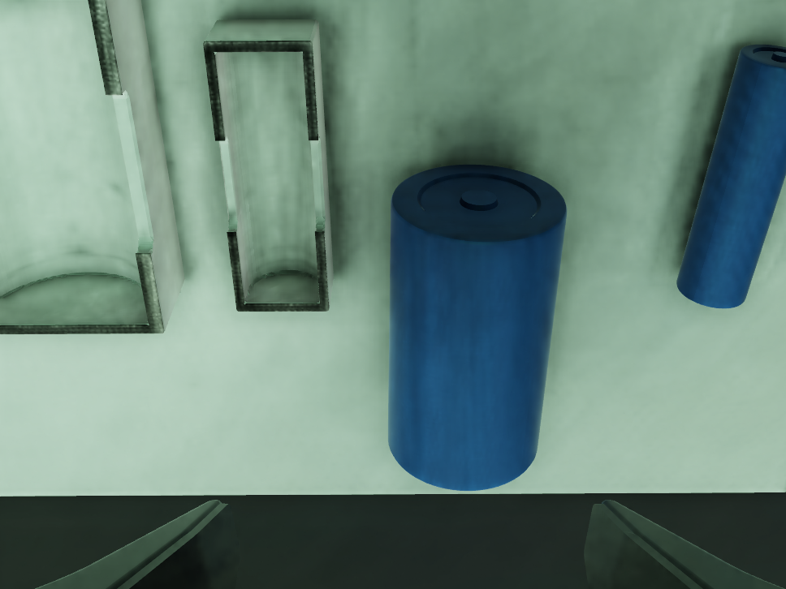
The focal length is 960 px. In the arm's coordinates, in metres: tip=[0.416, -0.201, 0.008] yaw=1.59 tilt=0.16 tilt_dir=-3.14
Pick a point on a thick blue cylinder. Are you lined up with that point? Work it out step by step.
Thick blue cylinder: at (450, 308)
Spot straight below the gripper: (411, 296)
Offset right in the picture ≈ 0.007 m
Offset up in the picture ≈ 0.000 m
Picture right, in the arm's axes = (cos(yaw), sin(yaw)) = (cos(1.59), sin(1.59)) = (-0.019, 1.000)
Picture up, in the arm's axes = (-sin(yaw), cos(yaw)) = (-1.000, -0.019)
Move = offset right × picture right + offset up × picture up = 0.007 × (-0.019, 1.000) + 0.000 × (-1.000, -0.019) = (0.000, 0.007) m
Target = tip + move = (0.416, -0.201) + (0.000, 0.007) = (0.416, -0.194) m
Distance to move = √(0.000² + 0.007²) = 0.007 m
Lined up (within 0.02 m)? 0.007 < 0.02, so yes
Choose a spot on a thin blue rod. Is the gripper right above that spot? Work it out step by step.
Thin blue rod: at (756, 131)
Spot straight below the gripper: (411, 296)
Offset right in the picture ≈ 0.063 m
Offset up in the picture ≈ 0.026 m
Picture right, in the arm's axes = (cos(yaw), sin(yaw)) = (cos(1.59), sin(1.59)) = (-0.019, 1.000)
Picture up, in the arm's axes = (-sin(yaw), cos(yaw)) = (-1.000, -0.019)
Move = offset right × picture right + offset up × picture up = 0.063 × (-0.019, 1.000) + 0.026 × (-1.000, -0.019) = (-0.027, 0.063) m
Target = tip + move = (0.416, -0.201) + (-0.027, 0.063) = (0.389, -0.138) m
Distance to move = √((-0.027)² + 0.063²) = 0.069 m
Lined up (within 0.02 m)? 0.069 ≥ 0.02, so no
